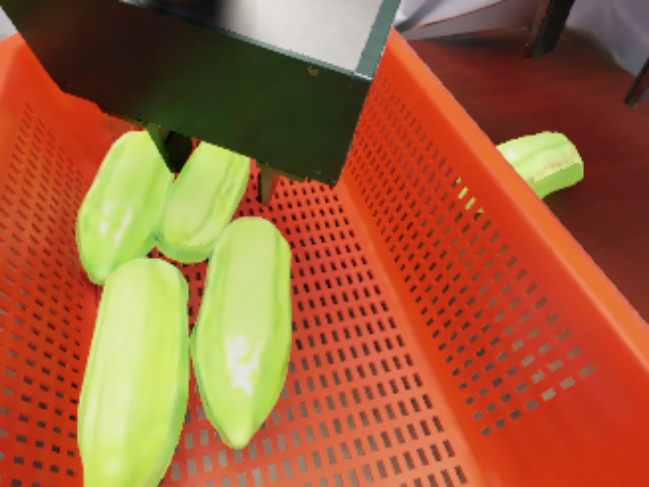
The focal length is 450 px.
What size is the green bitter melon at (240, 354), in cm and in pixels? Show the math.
True size ≈ 11.5 cm
Opposite edges: (240, 219), (240, 449)
Size in pixels = 449 - 219 = 230 px
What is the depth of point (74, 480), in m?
0.197
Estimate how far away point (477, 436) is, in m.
0.224
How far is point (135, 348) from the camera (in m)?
0.203
